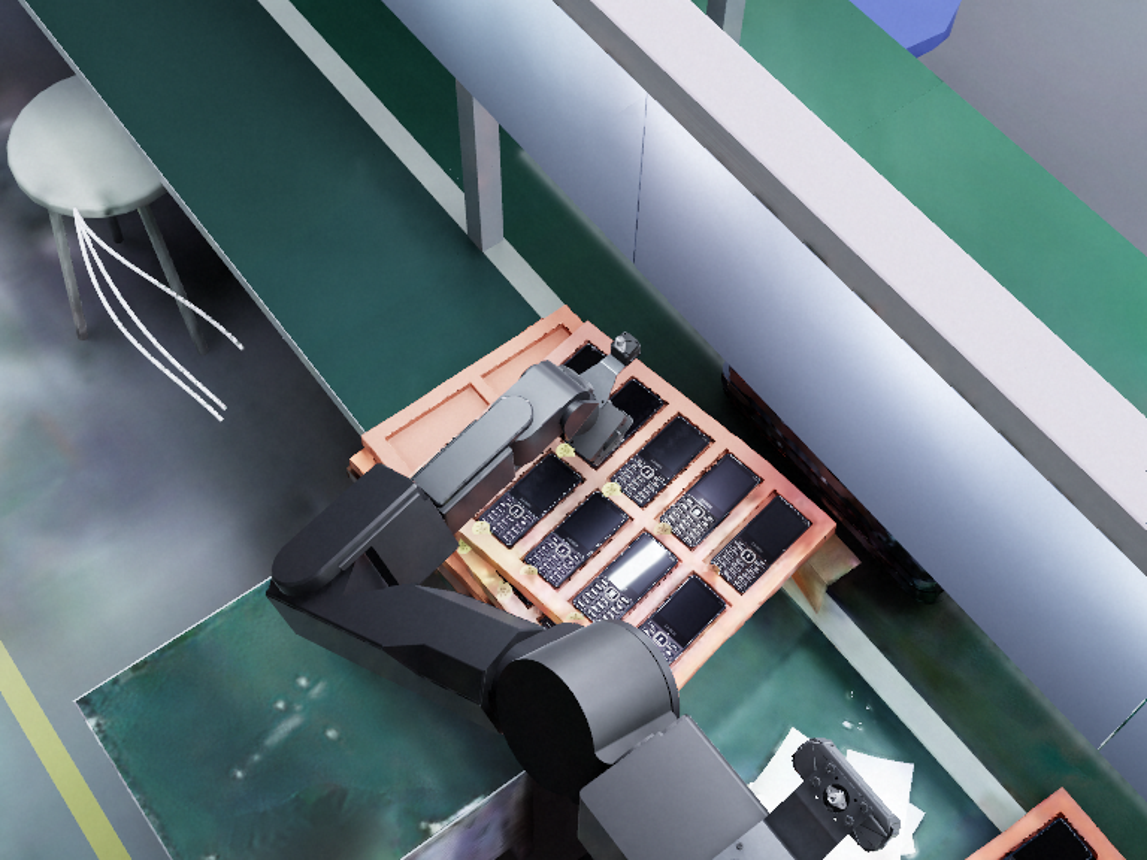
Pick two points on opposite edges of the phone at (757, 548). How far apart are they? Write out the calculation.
Real size ≈ 5.4 cm
Edges: (740, 531), (773, 564)
Size in the image = √((773 − 740)² + (564 − 531)²) = 47 px
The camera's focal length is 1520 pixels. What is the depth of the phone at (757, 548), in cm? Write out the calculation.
Depth = focal length × real size ÷ size in the image = 1520 × 5.4 ÷ 47 = 174.6 cm
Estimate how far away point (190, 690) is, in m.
2.138
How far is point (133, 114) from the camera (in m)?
2.272
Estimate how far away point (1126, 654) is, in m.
1.106
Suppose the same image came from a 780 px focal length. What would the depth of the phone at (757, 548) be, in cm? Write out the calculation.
Depth = focal length × real size ÷ size in the image = 780 × 5.4 ÷ 47 = 89.6 cm
